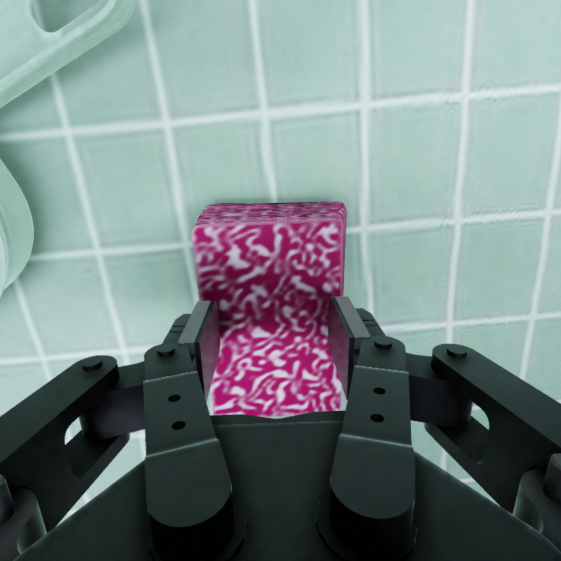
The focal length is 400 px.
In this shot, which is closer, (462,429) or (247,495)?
(247,495)

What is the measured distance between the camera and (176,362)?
10.6 cm

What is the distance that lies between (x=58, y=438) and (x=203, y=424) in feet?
0.120

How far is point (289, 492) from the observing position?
0.067 m

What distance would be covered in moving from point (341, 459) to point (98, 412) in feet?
0.230

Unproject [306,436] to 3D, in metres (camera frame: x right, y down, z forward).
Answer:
(0.005, 0.031, 0.080)

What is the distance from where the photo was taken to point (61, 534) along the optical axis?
60 millimetres

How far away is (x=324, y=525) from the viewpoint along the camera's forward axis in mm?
60

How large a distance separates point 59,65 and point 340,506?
0.457ft

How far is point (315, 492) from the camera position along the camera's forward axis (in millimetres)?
67

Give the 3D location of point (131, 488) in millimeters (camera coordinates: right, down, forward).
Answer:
(-26, 36, 68)

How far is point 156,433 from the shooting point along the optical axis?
2.85 inches

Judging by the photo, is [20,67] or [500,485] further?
[20,67]

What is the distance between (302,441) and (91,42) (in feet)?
0.406

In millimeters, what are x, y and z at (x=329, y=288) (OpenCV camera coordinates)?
(20, 3, 160)

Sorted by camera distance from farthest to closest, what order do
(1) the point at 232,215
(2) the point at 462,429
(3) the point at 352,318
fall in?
(1) the point at 232,215, (3) the point at 352,318, (2) the point at 462,429

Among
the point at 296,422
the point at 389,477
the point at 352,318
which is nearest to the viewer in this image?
the point at 389,477

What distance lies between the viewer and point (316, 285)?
15.9cm

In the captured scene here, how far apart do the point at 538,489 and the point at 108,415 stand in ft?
0.320

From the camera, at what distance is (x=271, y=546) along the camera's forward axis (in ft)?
0.190

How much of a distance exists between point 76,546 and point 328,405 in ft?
0.430

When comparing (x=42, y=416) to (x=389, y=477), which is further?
(x=42, y=416)

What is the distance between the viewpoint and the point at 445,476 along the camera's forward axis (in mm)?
70
